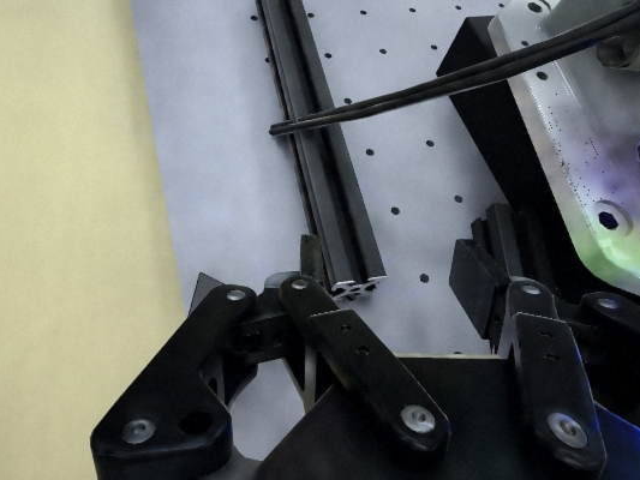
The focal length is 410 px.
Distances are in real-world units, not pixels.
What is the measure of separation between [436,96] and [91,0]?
0.266 metres

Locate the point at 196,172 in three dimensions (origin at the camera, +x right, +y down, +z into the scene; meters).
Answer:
(-0.068, -0.037, 0.224)

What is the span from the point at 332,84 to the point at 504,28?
105 millimetres

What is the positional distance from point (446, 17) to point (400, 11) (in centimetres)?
3.8

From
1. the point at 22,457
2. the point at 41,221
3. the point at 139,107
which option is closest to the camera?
the point at 22,457

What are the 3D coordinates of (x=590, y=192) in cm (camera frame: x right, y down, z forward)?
(10.9, -1.9, 17.2)

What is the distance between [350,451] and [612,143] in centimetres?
17.8

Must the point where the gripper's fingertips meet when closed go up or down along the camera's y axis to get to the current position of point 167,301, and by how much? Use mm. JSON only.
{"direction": "down", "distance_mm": 24}

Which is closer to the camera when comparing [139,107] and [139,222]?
[139,222]

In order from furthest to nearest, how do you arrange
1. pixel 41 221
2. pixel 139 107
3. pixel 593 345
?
pixel 139 107 → pixel 41 221 → pixel 593 345

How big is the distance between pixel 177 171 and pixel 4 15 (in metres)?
0.176

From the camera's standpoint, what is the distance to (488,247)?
229 millimetres

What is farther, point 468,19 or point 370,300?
point 468,19

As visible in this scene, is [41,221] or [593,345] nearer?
[593,345]

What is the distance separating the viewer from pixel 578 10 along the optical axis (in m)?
0.196

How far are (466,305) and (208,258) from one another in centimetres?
12.0

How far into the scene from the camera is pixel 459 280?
0.533ft

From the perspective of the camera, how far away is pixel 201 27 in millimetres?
276

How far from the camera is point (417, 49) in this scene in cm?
30.6

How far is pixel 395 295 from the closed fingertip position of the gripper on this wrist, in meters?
0.048

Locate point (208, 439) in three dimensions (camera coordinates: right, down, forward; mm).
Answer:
(-20, 35, 72)

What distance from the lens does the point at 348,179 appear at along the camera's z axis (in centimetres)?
21.0

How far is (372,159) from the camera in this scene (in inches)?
9.90

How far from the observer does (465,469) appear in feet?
0.233

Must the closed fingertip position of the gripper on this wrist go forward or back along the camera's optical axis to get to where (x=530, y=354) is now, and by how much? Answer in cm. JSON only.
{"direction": "back", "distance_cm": 8.3}

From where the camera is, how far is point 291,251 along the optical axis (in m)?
0.214

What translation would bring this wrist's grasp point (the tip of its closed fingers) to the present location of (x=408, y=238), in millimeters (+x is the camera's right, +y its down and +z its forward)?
(22, -7, 59)
